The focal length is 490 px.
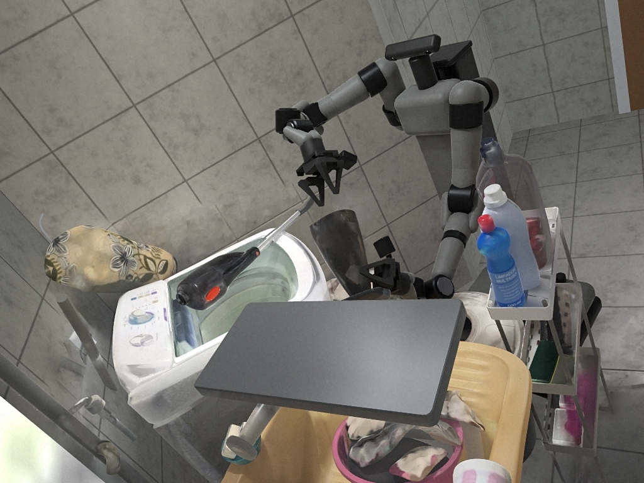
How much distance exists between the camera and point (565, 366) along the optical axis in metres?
1.112

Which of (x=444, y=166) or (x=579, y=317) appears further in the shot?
(x=444, y=166)

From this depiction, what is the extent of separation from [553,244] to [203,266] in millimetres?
961

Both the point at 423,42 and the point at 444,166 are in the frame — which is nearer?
the point at 423,42

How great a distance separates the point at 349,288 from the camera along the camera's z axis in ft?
3.487

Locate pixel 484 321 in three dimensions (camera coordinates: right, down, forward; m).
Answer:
(0.490, 0.240, 1.474)

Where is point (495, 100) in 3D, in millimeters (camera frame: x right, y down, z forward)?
(469, -381, 1319)

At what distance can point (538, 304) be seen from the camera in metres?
1.064

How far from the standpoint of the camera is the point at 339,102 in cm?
148.0

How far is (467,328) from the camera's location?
175.2cm

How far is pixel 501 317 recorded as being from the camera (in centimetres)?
107.7

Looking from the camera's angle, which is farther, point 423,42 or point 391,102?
point 391,102

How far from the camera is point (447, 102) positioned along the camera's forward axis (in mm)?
1349

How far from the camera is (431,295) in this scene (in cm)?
117.2

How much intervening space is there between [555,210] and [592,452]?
2.108 feet

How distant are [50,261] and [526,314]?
53.68 inches

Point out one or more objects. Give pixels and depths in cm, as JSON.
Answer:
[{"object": "pale cloth", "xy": [423, 465], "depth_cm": 86.1}, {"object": "dark vacuum dust cup", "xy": [339, 234], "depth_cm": 105.4}, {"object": "grey striped cloth", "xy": [373, 448], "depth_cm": 91.8}, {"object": "blue bottle", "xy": [487, 242], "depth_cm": 98.1}]

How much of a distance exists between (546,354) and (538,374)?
0.056 metres
